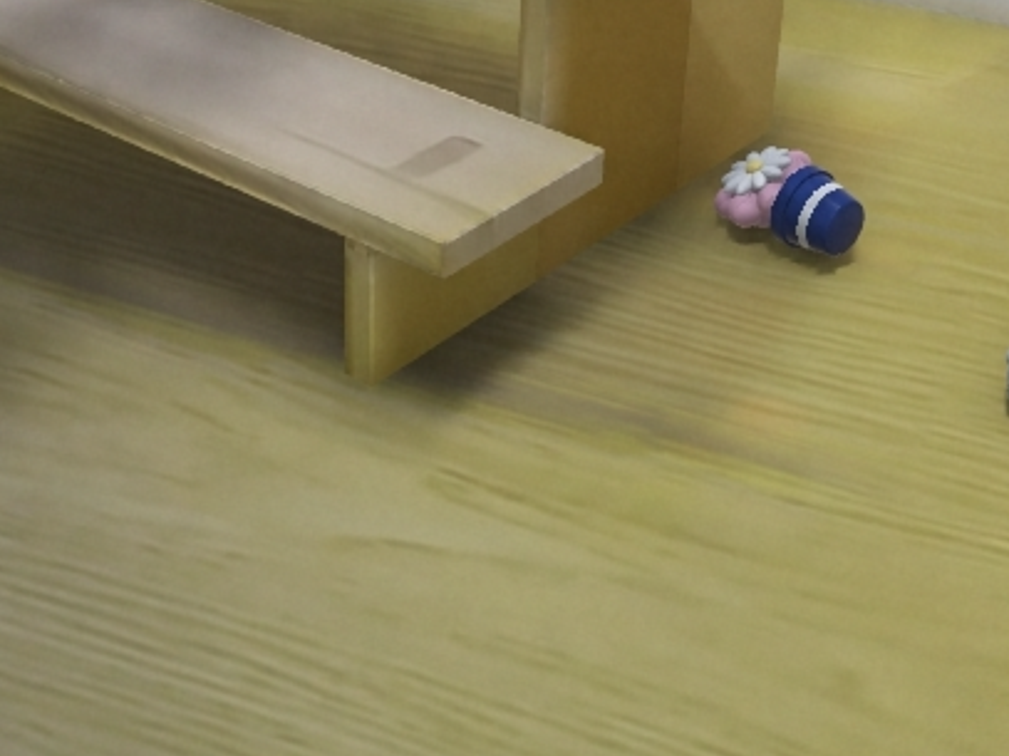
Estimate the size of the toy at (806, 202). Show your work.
True size: about 4.0 cm
Endpoints: (731, 173), (862, 225)
Apparent size = sqrt((862 - 731)^2 + (225 - 173)^2) = 141 px
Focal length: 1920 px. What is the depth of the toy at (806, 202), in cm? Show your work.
Depth = focal length * true size / apparent size = 1920 * 4.0 / 141 = 54.5 cm
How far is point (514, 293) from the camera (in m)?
0.498
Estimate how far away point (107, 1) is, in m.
0.529
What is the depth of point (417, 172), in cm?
45.1
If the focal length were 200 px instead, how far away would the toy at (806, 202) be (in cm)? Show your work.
Depth = focal length * true size / apparent size = 200 * 4.0 / 141 = 5.7 cm
